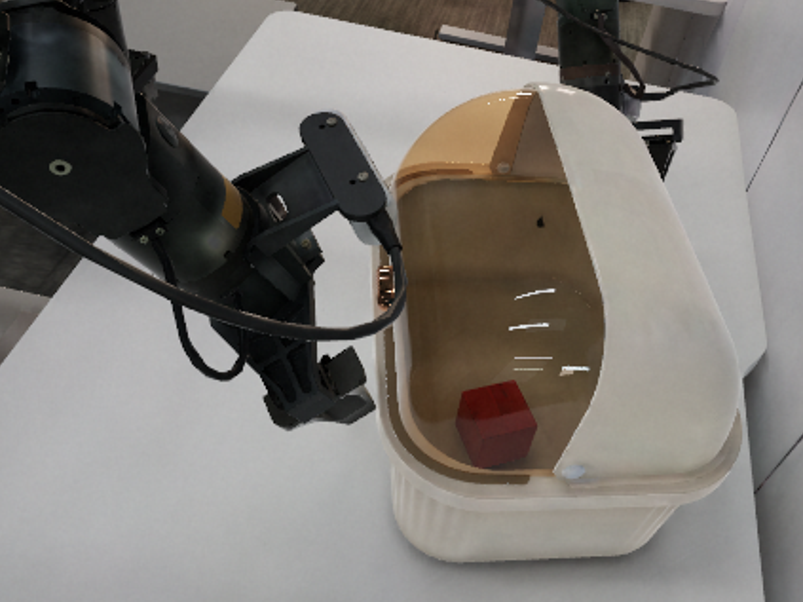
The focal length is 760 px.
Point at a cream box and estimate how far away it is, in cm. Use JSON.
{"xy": [541, 386], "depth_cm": 43.6}
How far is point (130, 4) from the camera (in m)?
1.631
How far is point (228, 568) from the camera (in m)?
0.566
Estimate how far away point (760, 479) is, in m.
0.736
